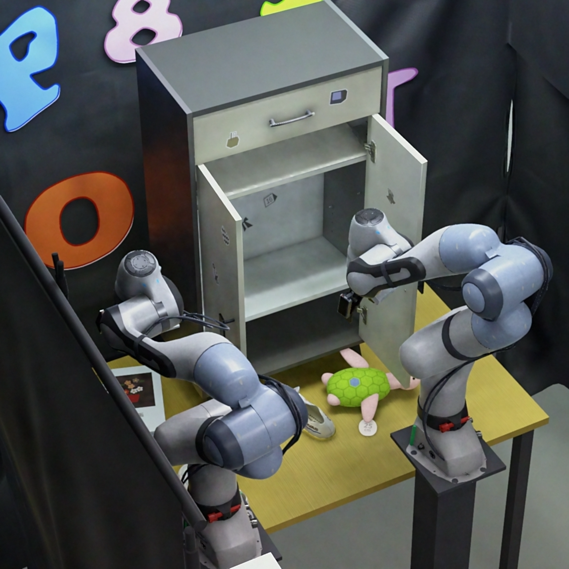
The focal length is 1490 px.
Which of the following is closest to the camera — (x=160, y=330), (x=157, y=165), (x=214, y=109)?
(x=160, y=330)

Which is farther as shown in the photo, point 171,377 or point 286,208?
point 286,208

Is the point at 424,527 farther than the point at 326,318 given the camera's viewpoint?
No

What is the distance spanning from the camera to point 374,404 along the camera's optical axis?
4115mm

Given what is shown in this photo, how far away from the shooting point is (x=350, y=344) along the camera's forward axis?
13.780 feet

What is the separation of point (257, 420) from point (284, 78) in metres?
0.985

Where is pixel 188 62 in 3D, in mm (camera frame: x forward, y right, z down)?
(3614, -233, -537)

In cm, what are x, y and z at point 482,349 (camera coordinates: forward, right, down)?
(332.2, 44.0, 14.4)

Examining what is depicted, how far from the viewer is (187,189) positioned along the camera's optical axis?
3612 mm

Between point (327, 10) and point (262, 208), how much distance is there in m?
0.623

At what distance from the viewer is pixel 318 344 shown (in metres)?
4.196

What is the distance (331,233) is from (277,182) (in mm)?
555

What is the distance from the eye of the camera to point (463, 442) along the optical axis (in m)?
3.589

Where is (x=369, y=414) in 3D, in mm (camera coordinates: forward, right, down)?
(4108, 234, 359)

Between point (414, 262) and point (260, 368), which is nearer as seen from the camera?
point (414, 262)

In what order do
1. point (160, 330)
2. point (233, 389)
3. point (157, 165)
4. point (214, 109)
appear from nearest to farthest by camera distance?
point (233, 389)
point (160, 330)
point (214, 109)
point (157, 165)

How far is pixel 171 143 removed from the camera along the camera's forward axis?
3624 millimetres

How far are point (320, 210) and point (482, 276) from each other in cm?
117.1

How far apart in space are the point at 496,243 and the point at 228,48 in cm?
88.6

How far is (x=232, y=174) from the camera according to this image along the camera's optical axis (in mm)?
3752

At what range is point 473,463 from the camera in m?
3.600

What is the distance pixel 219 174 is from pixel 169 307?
0.665m

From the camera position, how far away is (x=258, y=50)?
3.656m
